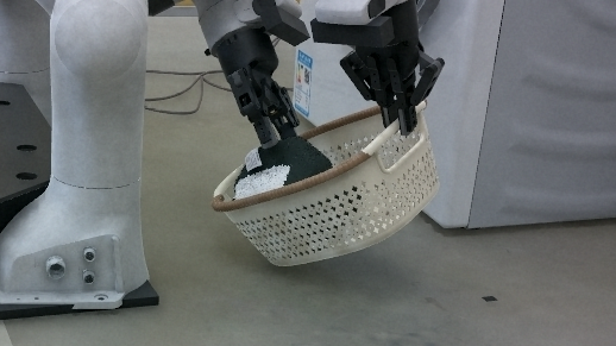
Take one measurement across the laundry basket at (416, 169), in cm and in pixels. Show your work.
Real span ≈ 26.3 cm
Edge pixels: (238, 228), (432, 150)
Span in pixels = sqrt((432 - 238)^2 + (228 - 150)^2) = 209 px
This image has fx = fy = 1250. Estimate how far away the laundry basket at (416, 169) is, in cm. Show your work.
Depth = focal length * real span / span in pixels = 1250 * 26.3 / 209 = 157.3 cm
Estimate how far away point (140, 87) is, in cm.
144.6
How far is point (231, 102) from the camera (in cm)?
234.5
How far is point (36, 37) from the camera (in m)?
1.91
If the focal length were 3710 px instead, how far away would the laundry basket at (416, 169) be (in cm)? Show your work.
Depth = focal length * real span / span in pixels = 3710 * 26.3 / 209 = 466.9 cm
